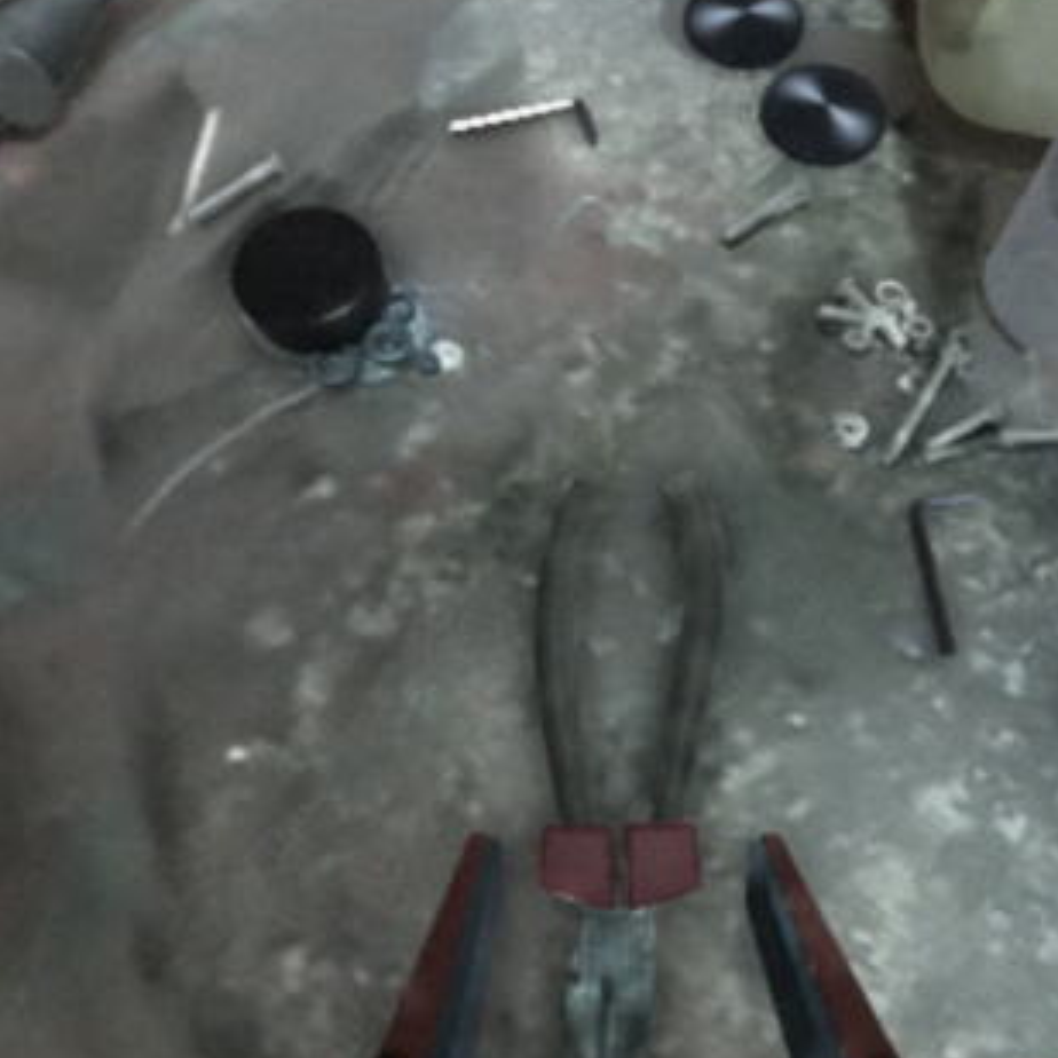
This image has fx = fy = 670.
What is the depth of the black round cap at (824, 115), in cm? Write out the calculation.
True size ≈ 4.6 cm
Opposite edges: (759, 115), (886, 115)
Size in the image = 886 − 759 = 127 px
Distance = focal length × true size ÷ size in the image = 670 × 4.6 ÷ 127 = 24.3 cm
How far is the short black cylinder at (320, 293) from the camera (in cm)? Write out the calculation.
True size ≈ 4.9 cm
Opposite edges: (271, 217), (355, 346)
Size in the image = √((355 − 271)² + (346 − 217)²) = 154 px
Distance = focal length × true size ÷ size in the image = 670 × 4.9 ÷ 154 = 21.3 cm
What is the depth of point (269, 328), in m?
0.209
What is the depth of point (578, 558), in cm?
19.5
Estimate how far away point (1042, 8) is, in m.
0.196
